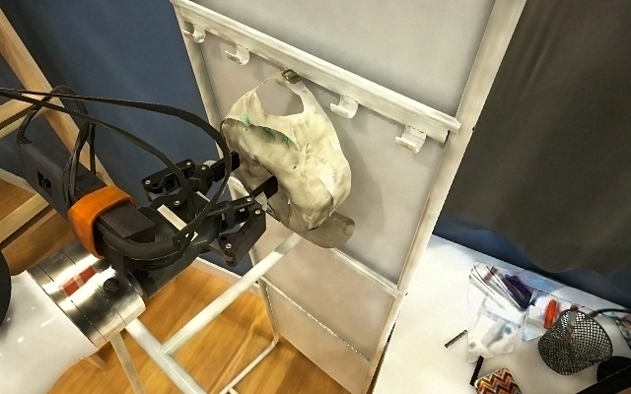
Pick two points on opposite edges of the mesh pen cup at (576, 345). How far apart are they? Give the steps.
Physical size ≈ 12.9 cm
Endpoints: (556, 372), (597, 321)
Size in pixels = √((597 − 556)² + (372 − 321)²) = 65 px
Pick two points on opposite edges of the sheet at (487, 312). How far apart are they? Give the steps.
Physical size ≈ 12.9 cm
Endpoints: (468, 312), (525, 313)
Size in pixels = √((525 − 468)² + (313 − 312)²) = 57 px
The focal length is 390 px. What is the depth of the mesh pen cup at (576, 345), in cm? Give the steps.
Depth = focal length × physical size ÷ size in pixels = 390 × 12.9 ÷ 65 = 77.4 cm
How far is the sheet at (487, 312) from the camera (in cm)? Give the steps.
Depth = focal length × physical size ÷ size in pixels = 390 × 12.9 ÷ 57 = 88.3 cm
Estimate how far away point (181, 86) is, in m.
1.03
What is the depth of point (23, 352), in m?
0.27
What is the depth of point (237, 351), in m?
1.48
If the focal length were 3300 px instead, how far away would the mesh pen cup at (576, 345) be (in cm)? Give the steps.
Depth = focal length × physical size ÷ size in pixels = 3300 × 12.9 ÷ 65 = 654.9 cm
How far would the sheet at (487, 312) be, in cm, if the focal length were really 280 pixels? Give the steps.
Depth = focal length × physical size ÷ size in pixels = 280 × 12.9 ÷ 57 = 63.4 cm
